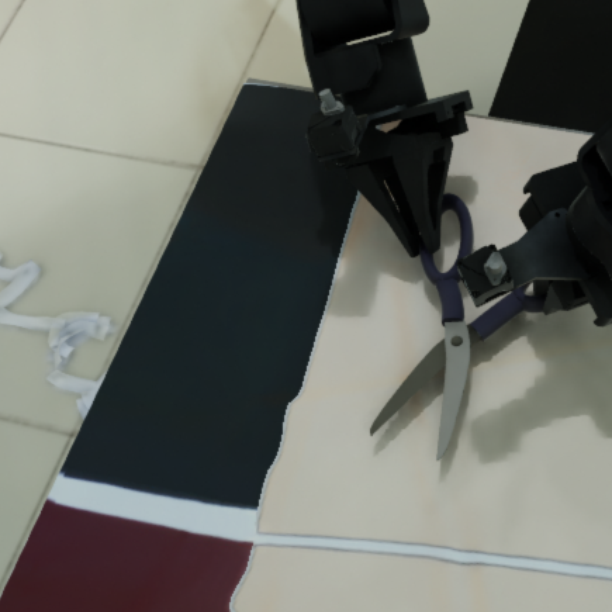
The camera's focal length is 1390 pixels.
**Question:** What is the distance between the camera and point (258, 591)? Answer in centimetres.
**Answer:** 89.1 cm

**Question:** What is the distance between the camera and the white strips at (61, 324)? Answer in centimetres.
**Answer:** 200.4 cm

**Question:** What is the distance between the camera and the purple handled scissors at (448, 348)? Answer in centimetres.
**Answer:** 92.1 cm

